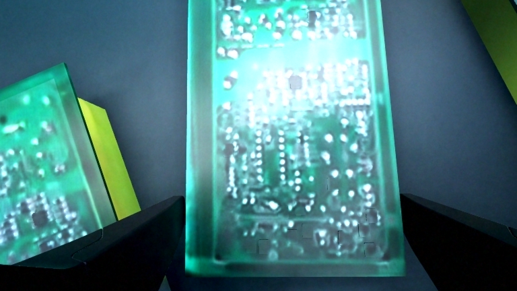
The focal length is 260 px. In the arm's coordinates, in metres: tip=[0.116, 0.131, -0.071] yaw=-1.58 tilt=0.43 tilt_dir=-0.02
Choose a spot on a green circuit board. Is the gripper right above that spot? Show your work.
Green circuit board: pixel (284, 138)
Where the gripper would land: (286, 203)
Offset right in the picture ≈ -0.002 m
Offset up in the picture ≈ 0.028 m
Picture right, in the arm's axes = (cos(yaw), sin(yaw)) = (cos(-1.58), sin(-1.58)) = (-0.009, -1.000)
Picture up, in the arm's axes = (-sin(yaw), cos(yaw)) = (1.000, -0.009)
Move = offset right · picture right + offset up · picture up = -0.002 · (-0.009, -1.000) + 0.028 · (1.000, -0.009) = (0.028, 0.002) m
New position = tip + move = (0.116, 0.131) + (0.028, 0.002) = (0.144, 0.133) m
Distance to move = √(0.028² + 0.002²) = 0.028 m
Lined up (within 0.02 m)? 0.028 ≥ 0.02, so no
